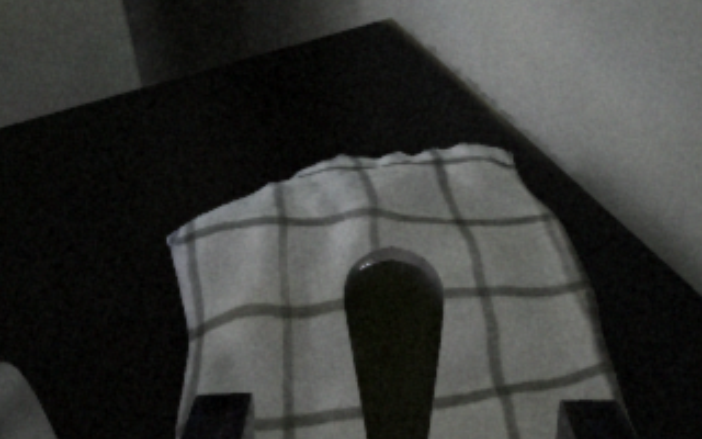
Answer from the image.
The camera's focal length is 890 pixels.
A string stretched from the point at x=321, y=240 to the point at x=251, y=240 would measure 2.6 cm.
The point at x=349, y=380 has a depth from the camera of 30.7 cm.
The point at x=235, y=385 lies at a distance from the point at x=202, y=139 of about 17.6 cm.
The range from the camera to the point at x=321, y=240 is 33.7 cm.
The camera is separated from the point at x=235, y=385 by 30.6 cm.
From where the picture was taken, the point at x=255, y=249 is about 32.9 cm away.
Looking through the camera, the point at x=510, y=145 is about 43.5 cm away.
